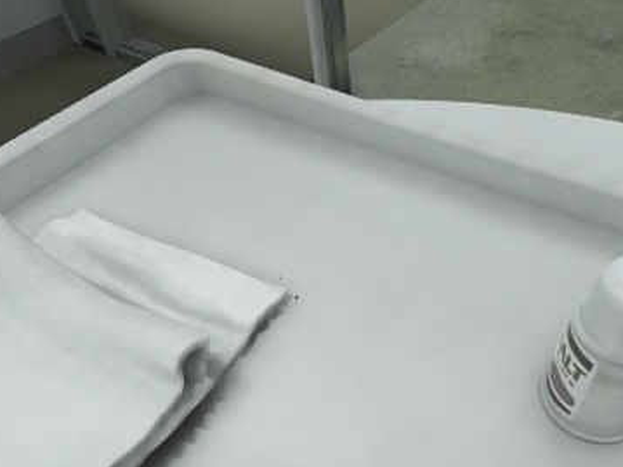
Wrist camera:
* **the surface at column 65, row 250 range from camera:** 311 mm.
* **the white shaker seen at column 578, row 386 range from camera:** 184 mm.
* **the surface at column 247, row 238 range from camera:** 310 mm.
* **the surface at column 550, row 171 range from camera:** 285 mm.
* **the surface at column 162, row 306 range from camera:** 279 mm.
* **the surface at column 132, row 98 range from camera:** 394 mm.
